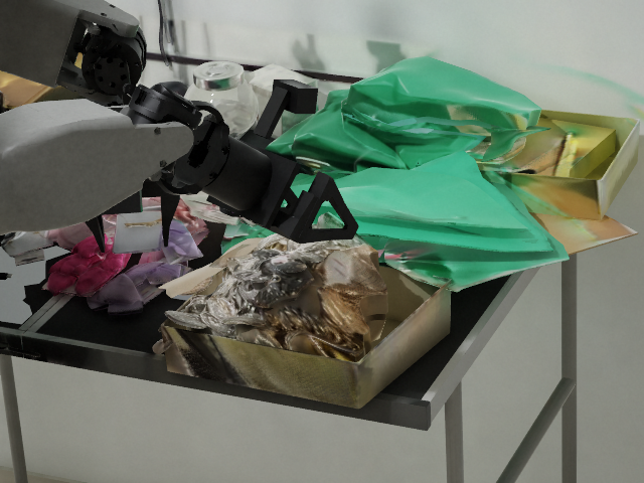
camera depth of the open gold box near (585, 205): 2.5 metres
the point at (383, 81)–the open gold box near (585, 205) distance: 0.3 metres
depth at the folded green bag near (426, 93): 2.6 metres
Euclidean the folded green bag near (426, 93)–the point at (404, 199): 0.2 metres
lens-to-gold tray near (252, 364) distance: 2.2 metres
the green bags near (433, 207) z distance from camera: 2.4 metres
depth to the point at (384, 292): 2.2 metres
